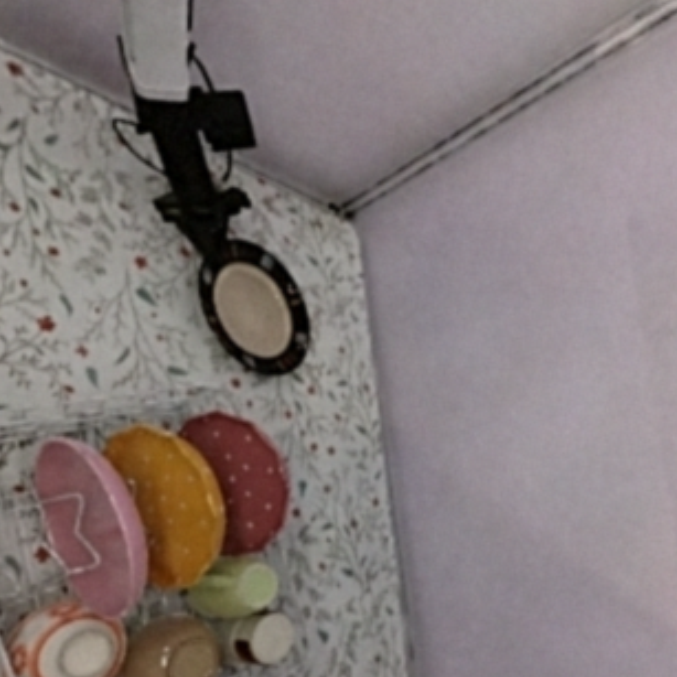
Looking at this photo, what's the depth of the spot at pixel (184, 616)? It's roughly 64 cm from the lens.
Say the depth of the beige brown rounded container at (184, 647). Depth: 58 cm.
How far back from the lens is the dark rimmed plate at (267, 336)? 94 cm or so.
How far away does the spot at pixel (622, 614) sit from the point where this was shot? About 64 cm.
So how far away from us is the spot at pixel (559, 488) in this picture? 77 cm from the camera.
